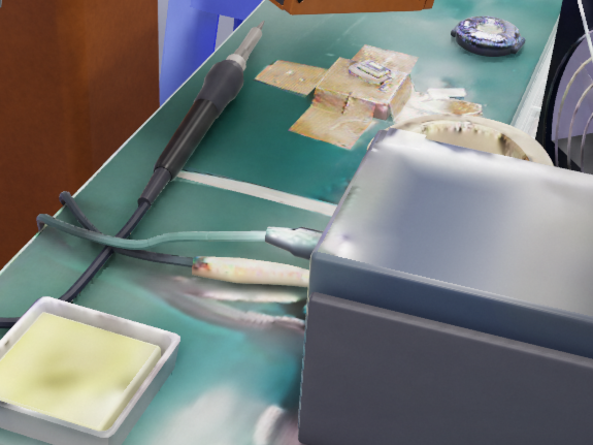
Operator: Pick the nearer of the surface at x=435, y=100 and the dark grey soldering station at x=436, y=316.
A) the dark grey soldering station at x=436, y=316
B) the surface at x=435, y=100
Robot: A) the dark grey soldering station at x=436, y=316
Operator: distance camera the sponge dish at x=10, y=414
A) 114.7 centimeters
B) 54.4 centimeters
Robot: B) 54.4 centimeters
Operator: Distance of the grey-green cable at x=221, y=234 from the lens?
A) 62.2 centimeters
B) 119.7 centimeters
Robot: A) 62.2 centimeters
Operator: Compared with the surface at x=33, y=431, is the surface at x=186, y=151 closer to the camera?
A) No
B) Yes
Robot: A) No
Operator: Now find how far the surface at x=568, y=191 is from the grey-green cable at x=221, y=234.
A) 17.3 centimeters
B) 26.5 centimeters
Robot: A) 17.3 centimeters
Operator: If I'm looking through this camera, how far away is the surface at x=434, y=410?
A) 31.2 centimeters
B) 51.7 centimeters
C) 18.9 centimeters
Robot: B) 51.7 centimeters
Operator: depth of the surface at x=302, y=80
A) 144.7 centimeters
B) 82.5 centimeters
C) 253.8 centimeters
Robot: B) 82.5 centimeters
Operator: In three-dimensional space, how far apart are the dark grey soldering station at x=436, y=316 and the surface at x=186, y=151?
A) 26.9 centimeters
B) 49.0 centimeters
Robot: A) 26.9 centimeters
